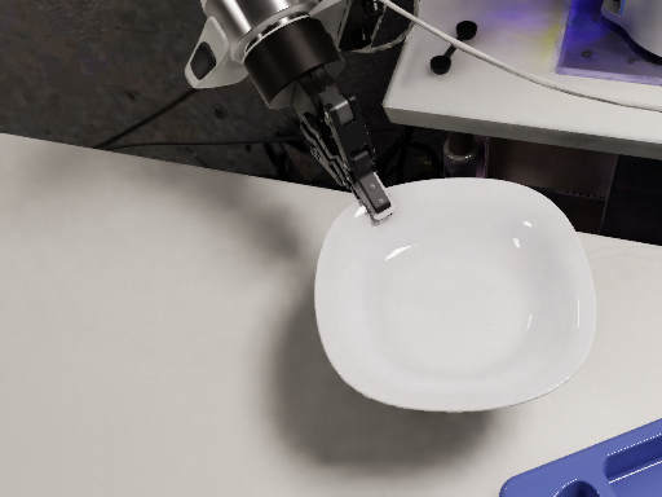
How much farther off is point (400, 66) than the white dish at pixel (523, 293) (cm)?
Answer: Point (400, 66) is 27.5 centimeters farther back.
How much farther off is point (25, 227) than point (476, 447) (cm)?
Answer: Point (25, 227) is 20.2 centimeters farther back.
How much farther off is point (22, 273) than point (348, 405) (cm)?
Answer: Point (22, 273) is 12.9 centimeters farther back.
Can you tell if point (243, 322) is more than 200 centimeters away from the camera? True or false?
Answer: false
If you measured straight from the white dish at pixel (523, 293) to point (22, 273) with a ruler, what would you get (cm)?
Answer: Approximately 50.8 centimeters.
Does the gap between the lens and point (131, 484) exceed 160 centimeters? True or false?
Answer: false
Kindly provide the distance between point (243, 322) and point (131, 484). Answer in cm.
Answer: 17.7 centimeters or so.
